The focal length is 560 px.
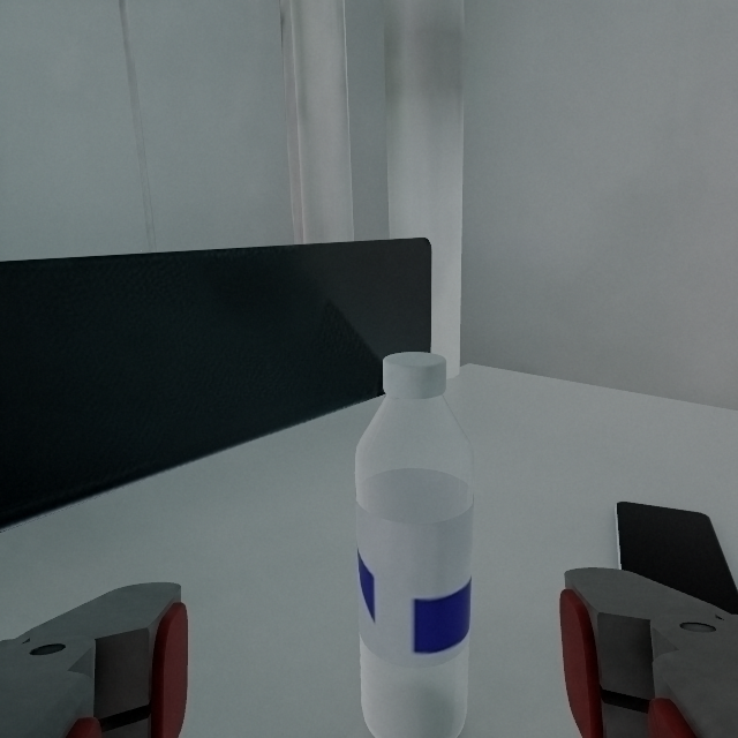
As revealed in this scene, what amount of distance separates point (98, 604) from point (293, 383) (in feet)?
2.027

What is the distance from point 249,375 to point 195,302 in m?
0.118

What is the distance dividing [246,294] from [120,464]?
0.237 metres

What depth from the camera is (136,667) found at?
0.390 feet

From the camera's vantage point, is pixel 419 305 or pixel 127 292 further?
pixel 419 305

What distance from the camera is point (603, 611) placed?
4.76 inches

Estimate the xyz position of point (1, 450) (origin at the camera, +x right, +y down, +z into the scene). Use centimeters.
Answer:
(-33.1, 7.3, 50.8)

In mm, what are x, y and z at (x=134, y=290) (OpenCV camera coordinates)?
(-240, -81, 575)

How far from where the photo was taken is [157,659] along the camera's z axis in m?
0.123

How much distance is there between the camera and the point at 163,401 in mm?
618

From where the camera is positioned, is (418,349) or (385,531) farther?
(418,349)

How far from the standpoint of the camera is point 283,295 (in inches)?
28.32

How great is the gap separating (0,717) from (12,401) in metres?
0.508

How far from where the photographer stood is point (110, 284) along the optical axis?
21.89 inches

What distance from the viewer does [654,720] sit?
84 millimetres

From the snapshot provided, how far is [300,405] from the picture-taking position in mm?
772

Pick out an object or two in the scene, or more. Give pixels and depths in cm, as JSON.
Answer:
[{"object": "clear water bottle", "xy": [408, 543], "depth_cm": 26.6}]

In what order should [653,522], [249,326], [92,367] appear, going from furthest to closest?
[249,326] > [92,367] > [653,522]
